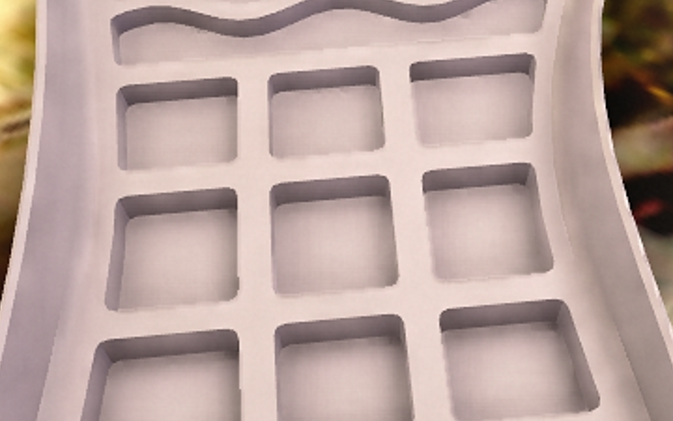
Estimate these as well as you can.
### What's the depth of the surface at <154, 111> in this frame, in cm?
15.4 cm

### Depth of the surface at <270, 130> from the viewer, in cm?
14.8 cm

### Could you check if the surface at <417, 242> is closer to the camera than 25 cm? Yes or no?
Yes

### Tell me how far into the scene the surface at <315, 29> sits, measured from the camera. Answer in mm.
162 mm

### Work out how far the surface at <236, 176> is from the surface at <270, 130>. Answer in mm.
9 mm

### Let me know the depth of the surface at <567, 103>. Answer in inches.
5.6 in

